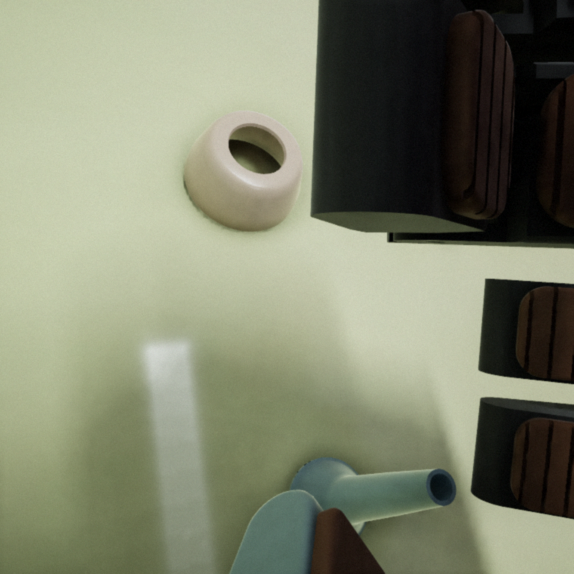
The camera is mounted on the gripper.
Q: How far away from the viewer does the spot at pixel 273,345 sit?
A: 157 millimeters
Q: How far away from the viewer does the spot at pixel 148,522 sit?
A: 128 millimeters
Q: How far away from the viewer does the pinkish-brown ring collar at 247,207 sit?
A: 160 millimeters
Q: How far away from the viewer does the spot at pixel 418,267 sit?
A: 188 millimeters
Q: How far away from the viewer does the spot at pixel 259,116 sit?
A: 167 millimeters
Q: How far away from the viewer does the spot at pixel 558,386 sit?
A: 187 millimeters
